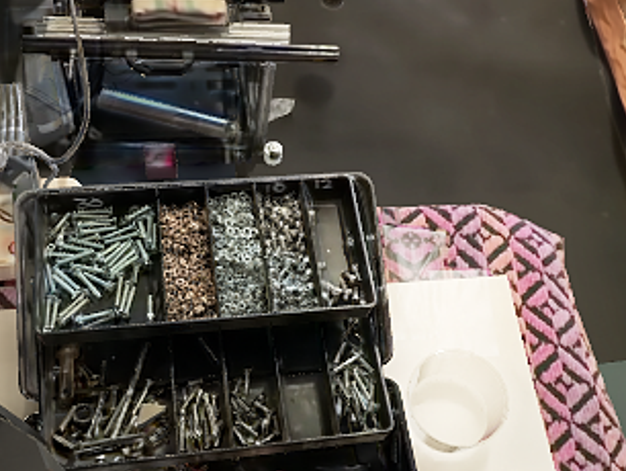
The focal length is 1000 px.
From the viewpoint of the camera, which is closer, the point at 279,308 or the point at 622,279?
the point at 279,308

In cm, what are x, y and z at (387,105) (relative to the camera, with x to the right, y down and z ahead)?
(15.6, -27.0, 207.1)

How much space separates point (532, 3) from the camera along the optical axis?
2255mm

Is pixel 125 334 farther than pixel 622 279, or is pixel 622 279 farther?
pixel 622 279

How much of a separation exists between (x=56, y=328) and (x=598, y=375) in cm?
52.5

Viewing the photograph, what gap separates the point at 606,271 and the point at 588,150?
0.284 m

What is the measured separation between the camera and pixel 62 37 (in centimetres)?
164.2

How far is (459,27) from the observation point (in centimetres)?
219.5

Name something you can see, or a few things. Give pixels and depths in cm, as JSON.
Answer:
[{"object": "clear empty tub", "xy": [455, 410], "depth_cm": 94.6}]

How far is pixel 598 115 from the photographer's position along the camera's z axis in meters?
2.118

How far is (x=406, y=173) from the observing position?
78.52 inches

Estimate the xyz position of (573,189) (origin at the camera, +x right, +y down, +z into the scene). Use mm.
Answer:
(534, -94, 2019)

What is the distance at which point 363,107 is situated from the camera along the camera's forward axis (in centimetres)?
206.1

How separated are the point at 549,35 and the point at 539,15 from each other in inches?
2.38

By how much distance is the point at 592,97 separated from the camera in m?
2.141

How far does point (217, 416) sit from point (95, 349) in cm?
12.4

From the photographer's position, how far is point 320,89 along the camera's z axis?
2072 mm
